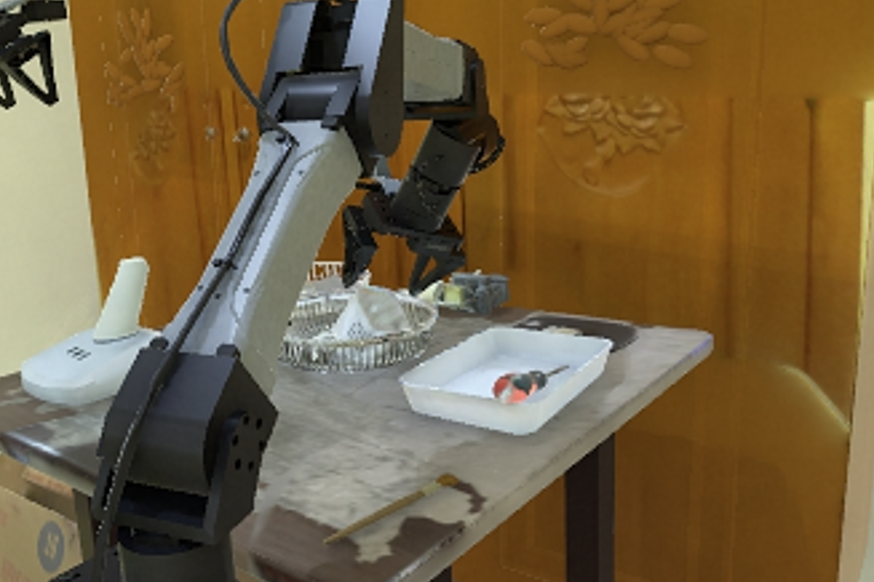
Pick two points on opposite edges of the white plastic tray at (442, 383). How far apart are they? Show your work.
True span ~ 17.2 cm
Edge pixels: (412, 369), (585, 389)
Span in pixels = sqrt((585 - 412)**2 + (389 - 369)**2) = 174 px
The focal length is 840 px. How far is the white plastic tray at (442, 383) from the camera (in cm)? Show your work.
Depth = focal length * true span / span in pixels = 840 * 17.2 / 174 = 83.0 cm
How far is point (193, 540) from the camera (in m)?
0.434
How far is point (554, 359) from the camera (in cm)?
92.8
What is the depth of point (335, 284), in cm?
124.5
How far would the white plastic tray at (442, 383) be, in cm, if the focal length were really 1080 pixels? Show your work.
Depth = focal length * true span / span in pixels = 1080 * 17.2 / 174 = 106.8 cm
